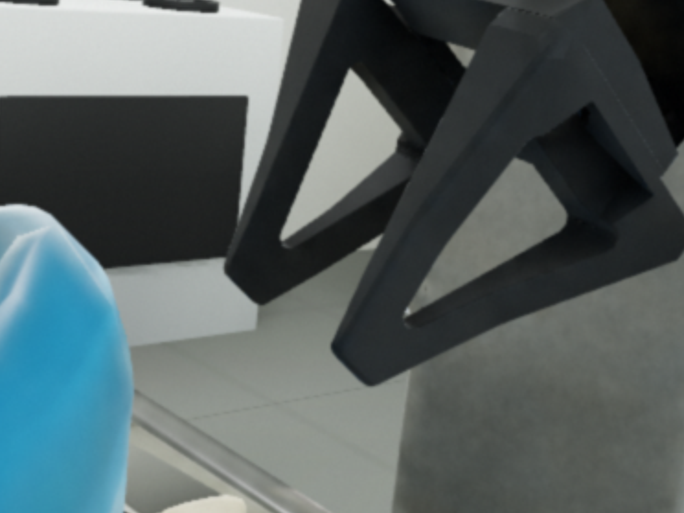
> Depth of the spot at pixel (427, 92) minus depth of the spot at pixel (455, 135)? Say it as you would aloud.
sixty-three millimetres
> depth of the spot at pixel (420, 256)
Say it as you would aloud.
two hundred seventy-one millimetres
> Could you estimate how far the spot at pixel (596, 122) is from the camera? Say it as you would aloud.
two hundred sixty-nine millimetres
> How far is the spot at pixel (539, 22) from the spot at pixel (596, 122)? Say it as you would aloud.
twenty-five millimetres
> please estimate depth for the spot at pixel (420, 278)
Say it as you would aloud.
two hundred seventy-four millimetres
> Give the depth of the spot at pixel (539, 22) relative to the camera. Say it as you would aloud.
two hundred fifty-eight millimetres
